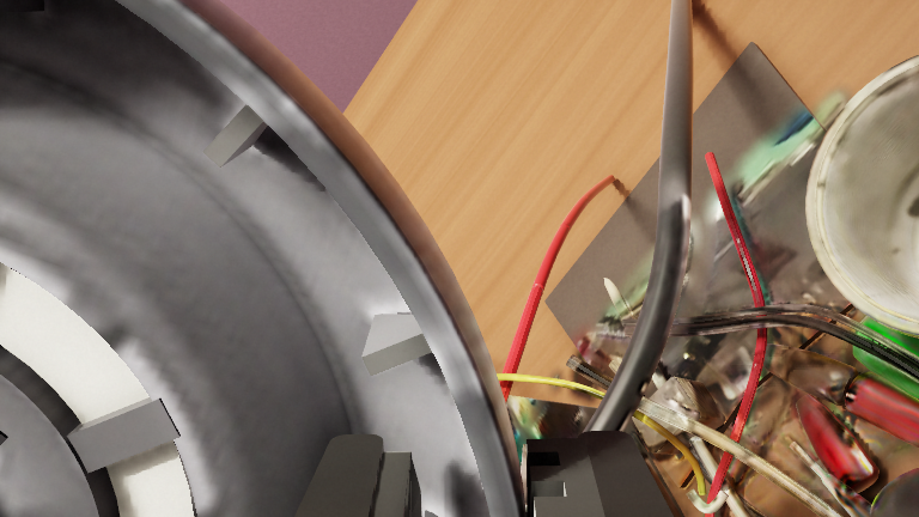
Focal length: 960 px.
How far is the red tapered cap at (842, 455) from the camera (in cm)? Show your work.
Physical size ≈ 3.6 cm
Edge pixels: (800, 398), (867, 488)
Apparent size = sqrt((867 - 800)^2 + (488 - 398)^2) = 112 px
Depth = focal length * physical size / apparent size = 960 * 3.6 / 112 = 30.9 cm
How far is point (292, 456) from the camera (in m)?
0.074
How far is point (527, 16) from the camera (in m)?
0.487
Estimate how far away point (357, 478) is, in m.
0.061
